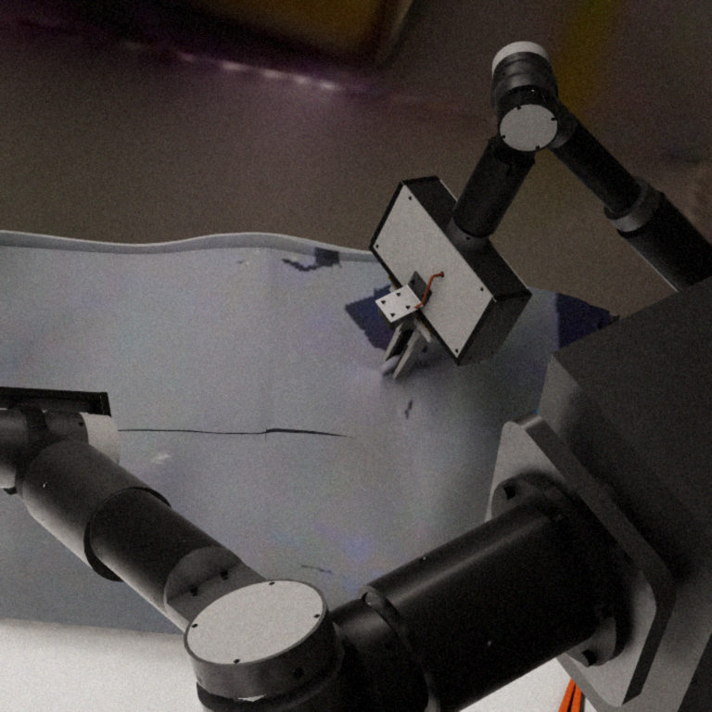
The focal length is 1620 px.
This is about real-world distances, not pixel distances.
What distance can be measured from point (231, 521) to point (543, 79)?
475mm

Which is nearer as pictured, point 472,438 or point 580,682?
point 580,682

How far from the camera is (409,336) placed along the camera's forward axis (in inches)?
59.28

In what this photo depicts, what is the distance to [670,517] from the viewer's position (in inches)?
37.72

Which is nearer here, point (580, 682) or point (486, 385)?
point (580, 682)

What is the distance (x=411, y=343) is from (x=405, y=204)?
13.2 centimetres

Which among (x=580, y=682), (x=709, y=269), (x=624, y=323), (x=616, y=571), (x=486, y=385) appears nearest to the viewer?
(x=616, y=571)

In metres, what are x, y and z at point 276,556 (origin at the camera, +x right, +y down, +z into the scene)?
(-0.071, 0.179, 1.449)

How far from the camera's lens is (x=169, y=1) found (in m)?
3.25

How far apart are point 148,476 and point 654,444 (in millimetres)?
606

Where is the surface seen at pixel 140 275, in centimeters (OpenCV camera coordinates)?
(-20.9, -7.8, 157.2)

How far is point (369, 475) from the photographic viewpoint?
1484 mm

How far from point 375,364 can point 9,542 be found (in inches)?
14.80

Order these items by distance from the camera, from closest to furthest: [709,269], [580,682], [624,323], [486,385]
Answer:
[624,323] → [580,682] → [709,269] → [486,385]

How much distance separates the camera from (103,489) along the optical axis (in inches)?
42.10

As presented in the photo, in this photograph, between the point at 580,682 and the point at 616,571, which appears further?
the point at 580,682

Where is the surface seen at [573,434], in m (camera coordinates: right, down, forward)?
(0.137, 0.049, 1.023)

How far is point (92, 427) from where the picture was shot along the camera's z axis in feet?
4.10

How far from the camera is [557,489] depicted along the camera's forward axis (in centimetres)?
98.2

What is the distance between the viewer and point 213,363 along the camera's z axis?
4.945 ft

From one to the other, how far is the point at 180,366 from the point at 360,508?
0.705 feet

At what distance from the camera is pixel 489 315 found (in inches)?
54.19

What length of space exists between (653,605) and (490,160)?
1.676 feet
